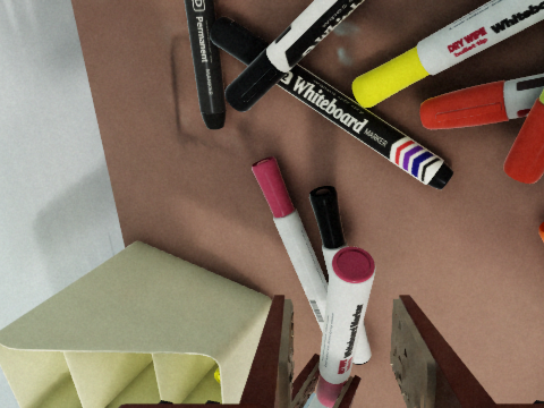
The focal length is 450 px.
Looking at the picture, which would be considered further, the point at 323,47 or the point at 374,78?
the point at 323,47

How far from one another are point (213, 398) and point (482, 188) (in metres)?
0.269

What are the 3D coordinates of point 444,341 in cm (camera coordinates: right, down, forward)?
(4.3, 3.4, 10.8)

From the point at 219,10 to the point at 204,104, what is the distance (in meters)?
0.053

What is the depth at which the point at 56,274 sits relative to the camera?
1.419 feet

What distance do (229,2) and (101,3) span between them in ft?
0.343

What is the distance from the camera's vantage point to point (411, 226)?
0.252m

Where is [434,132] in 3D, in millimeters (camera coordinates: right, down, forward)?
(82, -36, 221)

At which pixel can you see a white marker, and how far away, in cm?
(355, 283), 15.4 cm

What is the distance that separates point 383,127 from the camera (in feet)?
0.728

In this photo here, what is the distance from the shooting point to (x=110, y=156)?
14.79 inches

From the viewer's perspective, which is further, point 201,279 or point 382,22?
point 201,279

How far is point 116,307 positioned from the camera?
33.6 cm

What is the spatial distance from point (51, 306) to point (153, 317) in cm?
7.6

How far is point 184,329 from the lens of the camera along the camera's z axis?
1.044 ft

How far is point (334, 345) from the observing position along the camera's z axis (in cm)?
19.1

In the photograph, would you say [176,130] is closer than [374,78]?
No

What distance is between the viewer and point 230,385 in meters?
0.321
